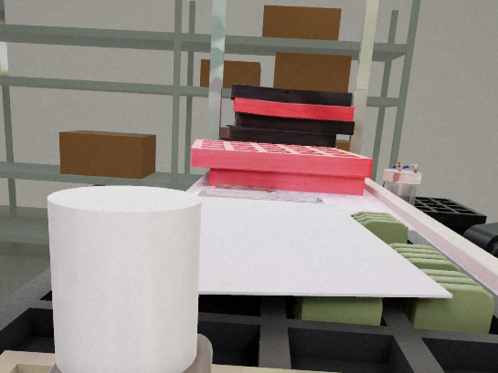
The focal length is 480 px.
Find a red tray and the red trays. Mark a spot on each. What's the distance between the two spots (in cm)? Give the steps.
Red tray: pixel (289, 183), depth ≈ 105.1 cm
Red trays: pixel (260, 154), depth ≈ 102.6 cm
Difference in the image plane ≈ 8.7 cm
Depth difference = 105.1 - 102.6 = 2.5 cm
Distance = √(difference in the image plane² + depth difference²) = √(8.7² + 2.5²) = 9.1 cm
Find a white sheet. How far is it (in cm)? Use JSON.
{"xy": [286, 243], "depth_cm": 37.5}
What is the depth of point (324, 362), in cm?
28.6
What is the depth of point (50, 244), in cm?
13.4
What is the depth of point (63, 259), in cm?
12.8
